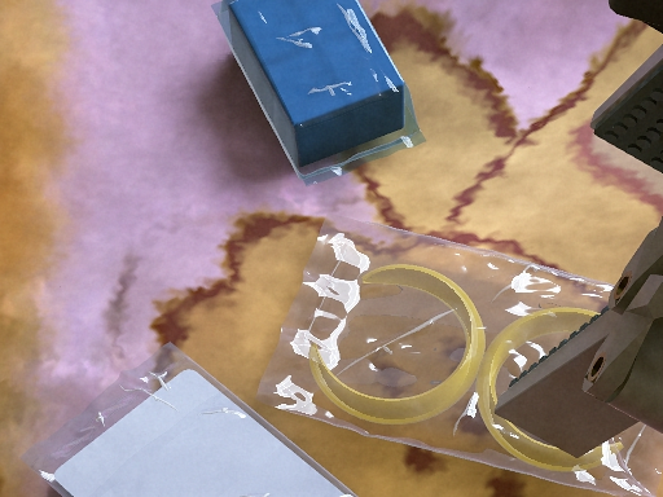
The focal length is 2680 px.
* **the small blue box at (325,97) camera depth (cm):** 62.6
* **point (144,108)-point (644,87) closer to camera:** point (644,87)
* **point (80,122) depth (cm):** 64.9
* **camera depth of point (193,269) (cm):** 62.5
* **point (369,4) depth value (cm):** 66.6
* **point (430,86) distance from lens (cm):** 65.7
